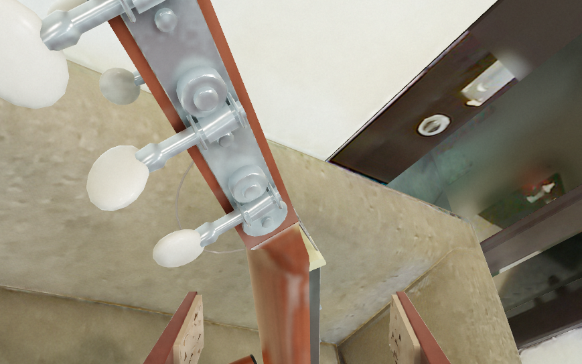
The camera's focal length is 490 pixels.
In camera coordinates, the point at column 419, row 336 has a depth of 6 in.
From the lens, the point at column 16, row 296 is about 32 in away.
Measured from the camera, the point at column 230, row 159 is 5 in away.
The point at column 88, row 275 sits 33 in from the camera.
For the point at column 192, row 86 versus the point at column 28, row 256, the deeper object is the point at column 28, row 256.
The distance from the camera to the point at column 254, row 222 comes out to 6 in.
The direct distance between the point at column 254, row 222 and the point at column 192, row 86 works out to 2 in.
